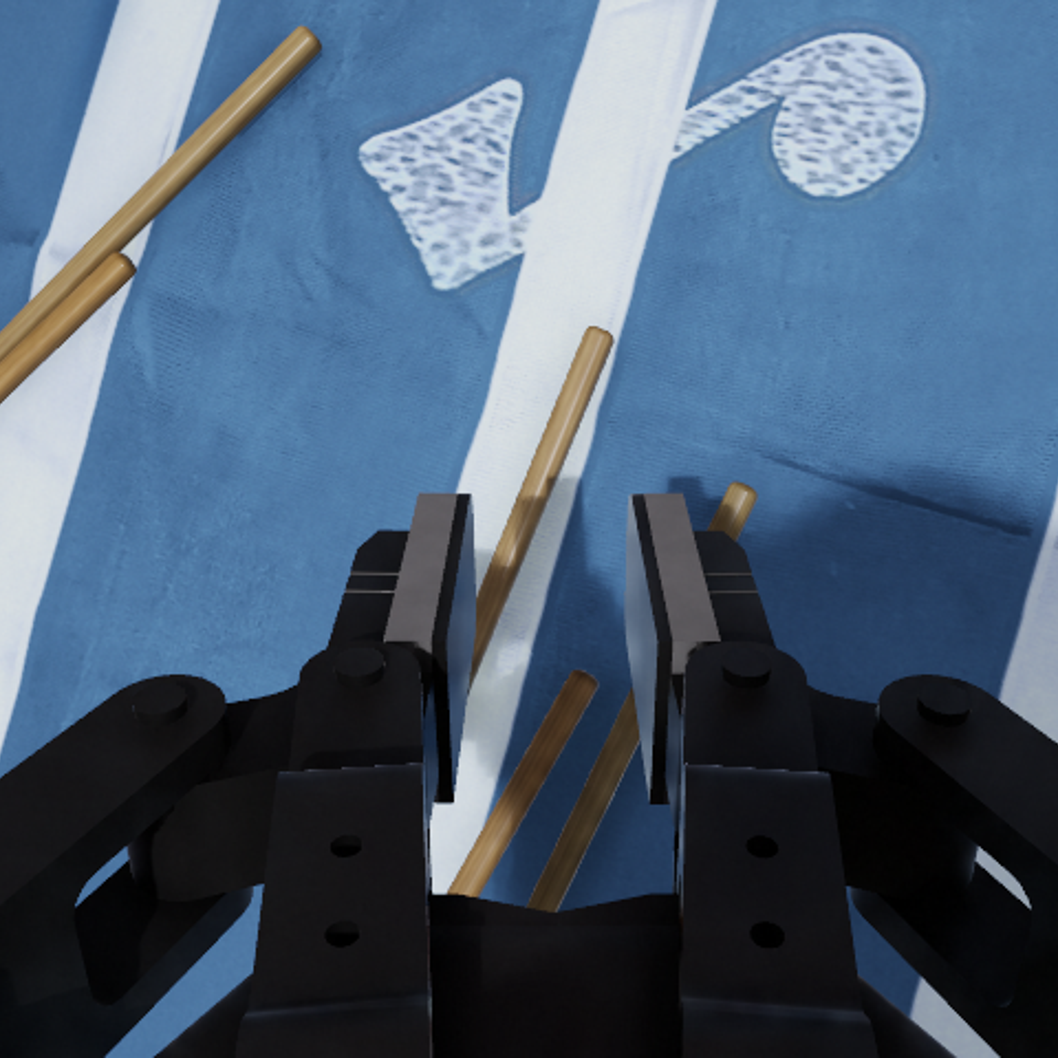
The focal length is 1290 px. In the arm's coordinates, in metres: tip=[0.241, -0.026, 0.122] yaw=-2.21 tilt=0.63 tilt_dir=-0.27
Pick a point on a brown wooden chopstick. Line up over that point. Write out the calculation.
Brown wooden chopstick: pixel (567, 849)
Spot straight below the gripper: (697, 602)
Gap right in the image ≈ -0.031 m
Gap up in the image ≈ -0.057 m
Image right, in the arm's axes = (cos(yaw), sin(yaw)) = (cos(-2.21), sin(-2.21)) = (-0.597, -0.803)
Image up, in the arm's axes = (-sin(yaw), cos(yaw)) = (0.803, -0.597)
Move = gap right × image right + gap up × image up = -0.031 × (-0.597, -0.803) + (-0.057) × (0.803, -0.597) = (-0.027, 0.059) m
New position = tip + move = (0.241, -0.026) + (-0.027, 0.059) = (0.214, 0.033) m
Distance to move = √((-0.027)² + 0.059²) = 0.065 m
Lined up already (within 0.02 m)? 0.065 ≥ 0.02, so no
